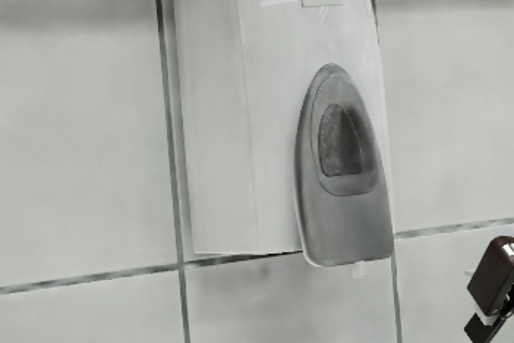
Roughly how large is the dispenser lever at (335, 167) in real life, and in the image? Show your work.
True span ≈ 14.8 cm
Edge pixels: (319, 69), (353, 276)
Span in pixels = sqrt((353 - 319)^2 + (276 - 69)^2) = 210 px
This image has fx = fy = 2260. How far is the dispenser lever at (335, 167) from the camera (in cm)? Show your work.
Distance = focal length * true span / span in pixels = 2260 * 14.8 / 210 = 159.3 cm
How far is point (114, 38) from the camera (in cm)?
159.3
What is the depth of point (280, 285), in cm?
169.3
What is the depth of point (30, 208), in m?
1.546
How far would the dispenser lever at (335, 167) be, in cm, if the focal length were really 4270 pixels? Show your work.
Distance = focal length * true span / span in pixels = 4270 * 14.8 / 210 = 300.9 cm
